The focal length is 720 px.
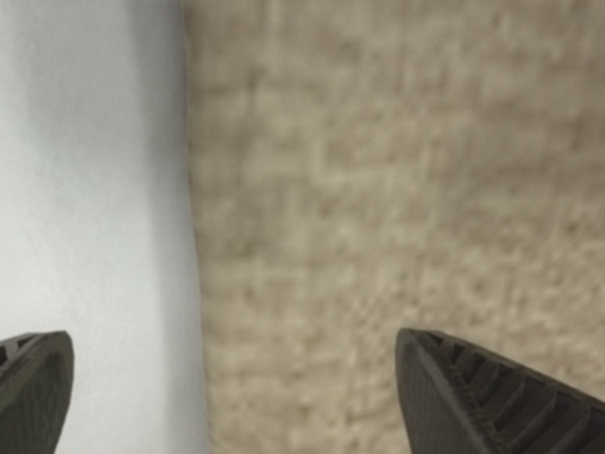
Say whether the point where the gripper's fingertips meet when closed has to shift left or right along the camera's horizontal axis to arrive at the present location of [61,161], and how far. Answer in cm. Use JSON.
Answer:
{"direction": "left", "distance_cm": 2.5}

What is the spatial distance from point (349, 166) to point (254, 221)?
14mm

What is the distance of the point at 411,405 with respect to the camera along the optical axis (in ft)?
0.265

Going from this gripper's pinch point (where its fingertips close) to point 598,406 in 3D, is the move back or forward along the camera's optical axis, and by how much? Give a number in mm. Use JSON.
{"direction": "back", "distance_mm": 25}

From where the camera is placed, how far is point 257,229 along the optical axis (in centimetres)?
9.5

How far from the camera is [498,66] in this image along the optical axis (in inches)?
3.58

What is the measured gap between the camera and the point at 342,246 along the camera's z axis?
9.8 centimetres

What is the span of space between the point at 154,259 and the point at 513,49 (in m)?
0.058

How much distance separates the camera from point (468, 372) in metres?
0.074

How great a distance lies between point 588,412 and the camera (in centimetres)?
6.6

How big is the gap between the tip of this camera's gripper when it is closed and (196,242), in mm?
16

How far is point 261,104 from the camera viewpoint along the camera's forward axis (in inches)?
3.42

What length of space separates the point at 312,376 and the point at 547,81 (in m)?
0.052

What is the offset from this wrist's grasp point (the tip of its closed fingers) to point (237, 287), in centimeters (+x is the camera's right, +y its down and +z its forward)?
(-0.1, -0.7, 0.7)

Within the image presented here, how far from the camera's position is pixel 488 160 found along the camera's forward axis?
0.318 ft

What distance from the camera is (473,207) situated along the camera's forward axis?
0.100 meters

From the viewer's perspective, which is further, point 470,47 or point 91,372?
point 91,372

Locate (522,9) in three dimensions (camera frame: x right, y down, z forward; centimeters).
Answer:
(2.7, -2.6, 8.8)

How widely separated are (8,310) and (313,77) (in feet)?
0.198

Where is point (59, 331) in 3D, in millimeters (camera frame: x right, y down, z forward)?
(-27, 12, 80)

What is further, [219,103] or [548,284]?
[548,284]

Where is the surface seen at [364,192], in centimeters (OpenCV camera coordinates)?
(0.8, -0.5, 9.5)

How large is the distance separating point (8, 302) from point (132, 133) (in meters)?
0.034

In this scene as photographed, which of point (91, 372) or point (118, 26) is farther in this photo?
point (91, 372)

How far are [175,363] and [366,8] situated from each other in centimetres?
6.5
